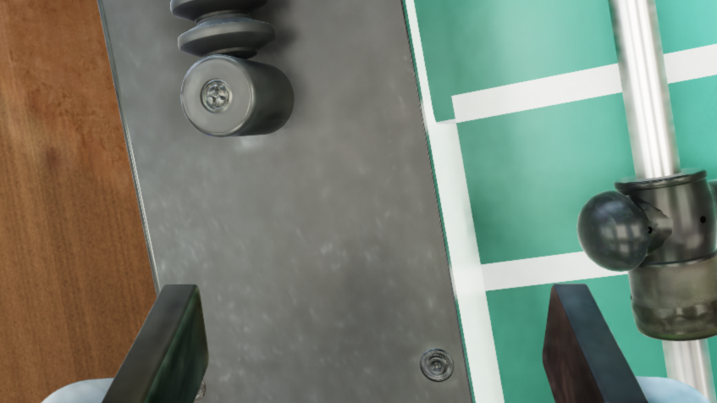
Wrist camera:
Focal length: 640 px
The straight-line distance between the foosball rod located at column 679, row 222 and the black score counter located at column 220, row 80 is 16.3 cm.
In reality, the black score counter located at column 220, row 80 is 2.4 cm wide.
